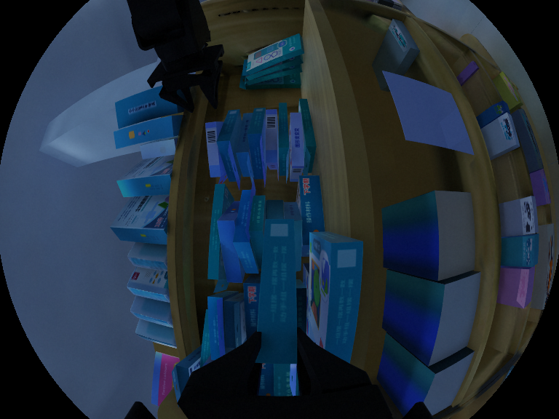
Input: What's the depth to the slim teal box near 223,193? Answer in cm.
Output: Looks like 34.0 cm.
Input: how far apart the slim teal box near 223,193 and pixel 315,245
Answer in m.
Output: It's about 0.206 m.
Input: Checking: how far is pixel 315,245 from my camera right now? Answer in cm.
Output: I'd say 20.4 cm.
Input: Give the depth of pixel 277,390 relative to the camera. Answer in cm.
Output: Looks like 22.8 cm.
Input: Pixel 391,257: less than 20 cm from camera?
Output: No.
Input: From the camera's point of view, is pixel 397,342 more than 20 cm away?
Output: Yes.
